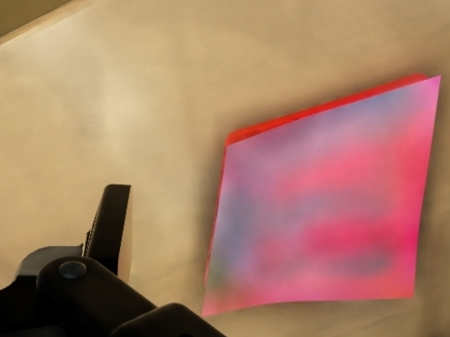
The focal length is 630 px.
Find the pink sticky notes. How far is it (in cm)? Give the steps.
Position in the image: (355, 184)
Endpoints: (219, 183), (421, 208)
Size in pixels = √((421 - 219)² + (208 - 183)²) = 204 px
Real size ≈ 6.0 cm
Depth = focal length · real size / size in pixels = 630 · 6.0 / 204 = 18.5 cm
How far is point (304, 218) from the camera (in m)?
0.19
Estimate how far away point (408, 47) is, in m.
0.18
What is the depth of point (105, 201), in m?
0.14
